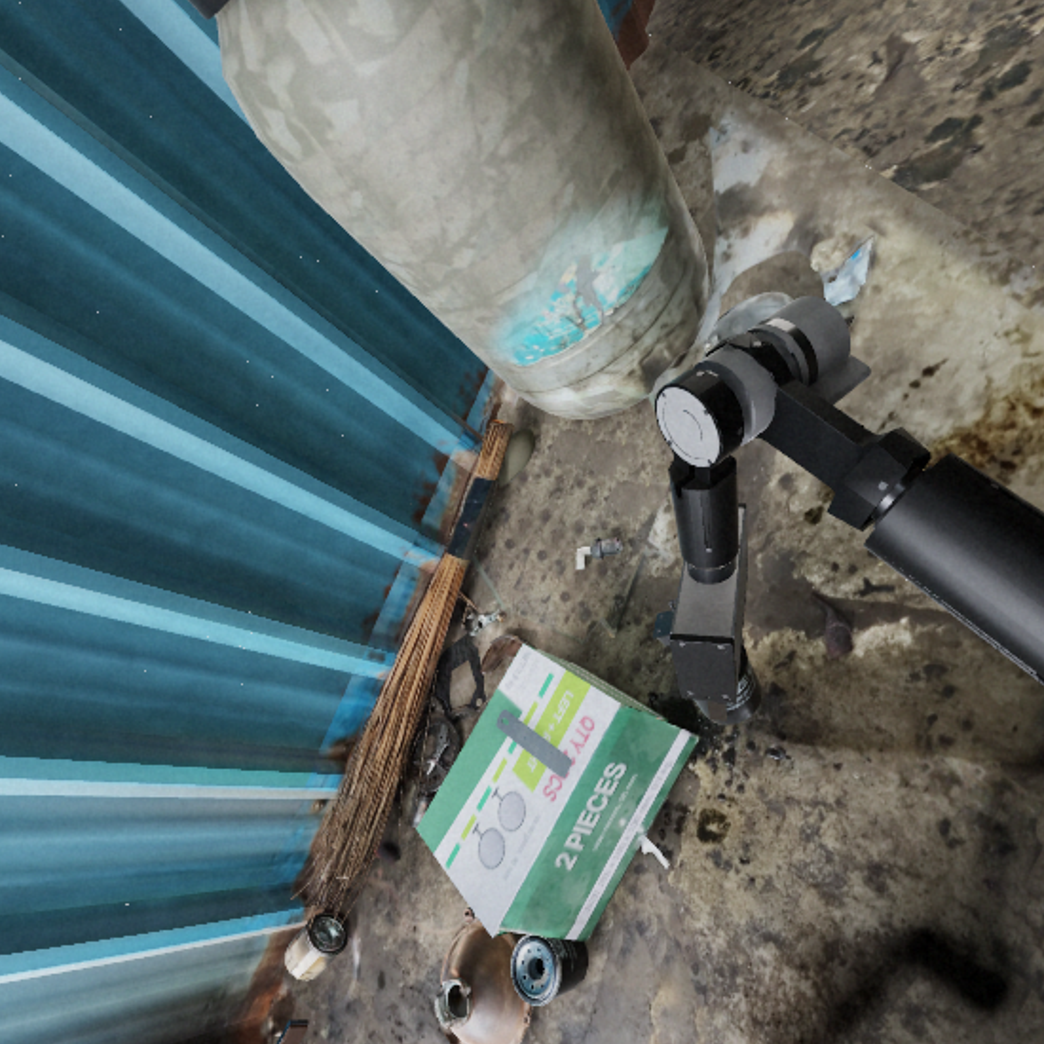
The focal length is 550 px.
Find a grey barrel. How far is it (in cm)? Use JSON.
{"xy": [450, 181], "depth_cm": 55.0}
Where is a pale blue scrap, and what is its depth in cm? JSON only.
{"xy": [845, 279], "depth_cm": 75.7}
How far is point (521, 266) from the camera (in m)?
0.637
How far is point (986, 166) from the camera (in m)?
0.709
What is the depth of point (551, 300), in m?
0.680
